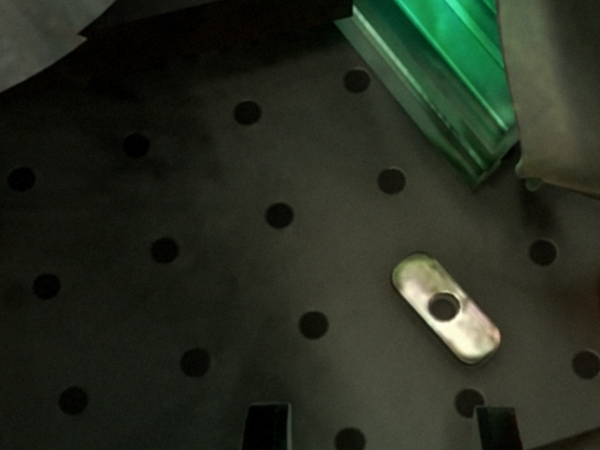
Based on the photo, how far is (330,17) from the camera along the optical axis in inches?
8.35

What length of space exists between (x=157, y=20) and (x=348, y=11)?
0.040 m

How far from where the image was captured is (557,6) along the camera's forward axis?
0.435ft

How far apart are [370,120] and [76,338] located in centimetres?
7.9

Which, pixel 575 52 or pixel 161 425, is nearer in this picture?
pixel 575 52

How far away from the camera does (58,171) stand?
0.231 m

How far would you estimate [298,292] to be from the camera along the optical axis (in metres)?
0.220

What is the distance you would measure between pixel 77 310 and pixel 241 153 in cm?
4.9

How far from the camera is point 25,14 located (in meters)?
0.185

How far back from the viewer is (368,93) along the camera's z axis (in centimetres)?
23.4

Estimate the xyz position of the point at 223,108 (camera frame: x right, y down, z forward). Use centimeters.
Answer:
(-1.7, -2.6, 23.4)

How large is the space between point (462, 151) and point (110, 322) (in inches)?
3.25

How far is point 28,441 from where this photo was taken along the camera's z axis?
212 millimetres

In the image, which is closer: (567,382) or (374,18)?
(567,382)

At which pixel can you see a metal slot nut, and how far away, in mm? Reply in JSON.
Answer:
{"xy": [473, 342], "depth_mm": 210}

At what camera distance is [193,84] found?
0.236 metres

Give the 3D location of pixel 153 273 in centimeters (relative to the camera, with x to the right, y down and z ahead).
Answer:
(-3.1, 1.0, 22.3)

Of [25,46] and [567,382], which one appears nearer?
[25,46]
